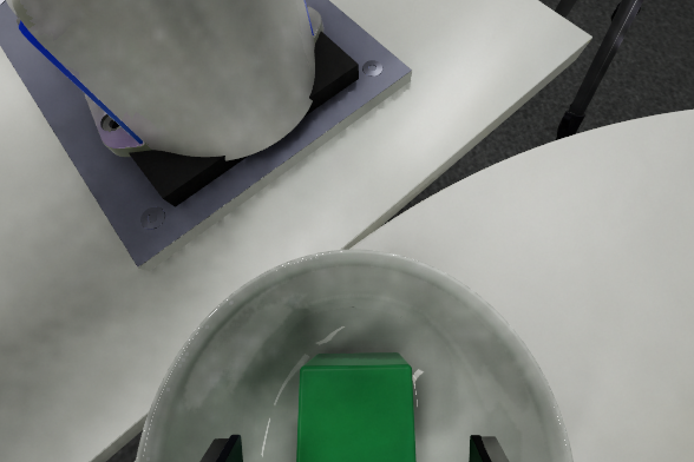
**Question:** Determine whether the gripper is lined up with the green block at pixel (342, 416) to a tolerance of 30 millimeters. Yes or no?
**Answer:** yes

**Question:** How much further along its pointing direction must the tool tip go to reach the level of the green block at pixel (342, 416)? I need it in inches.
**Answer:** approximately 1.3 inches

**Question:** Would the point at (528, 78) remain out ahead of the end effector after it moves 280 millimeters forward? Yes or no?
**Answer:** no

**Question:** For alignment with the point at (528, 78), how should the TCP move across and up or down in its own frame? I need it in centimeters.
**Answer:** 14.2 centimeters to the right, 17.9 centimeters up

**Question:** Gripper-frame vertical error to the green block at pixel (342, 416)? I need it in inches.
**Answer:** 0.6 inches down

